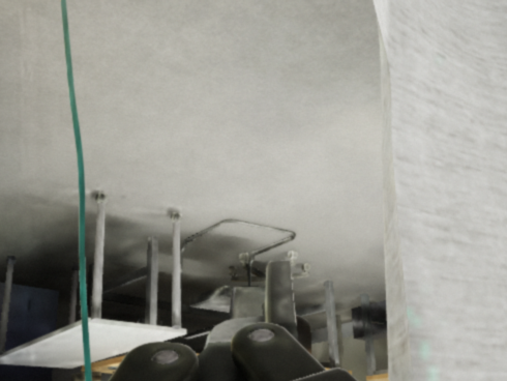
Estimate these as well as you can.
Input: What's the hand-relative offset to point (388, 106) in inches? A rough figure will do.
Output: left 0 inches / up 2 inches / forward 1 inch
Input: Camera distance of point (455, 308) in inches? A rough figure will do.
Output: 8 inches
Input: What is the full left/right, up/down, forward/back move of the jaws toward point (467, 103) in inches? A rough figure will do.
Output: right 2 inches / up 1 inch / forward 3 inches
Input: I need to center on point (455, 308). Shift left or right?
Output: right
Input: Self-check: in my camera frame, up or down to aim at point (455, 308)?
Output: down
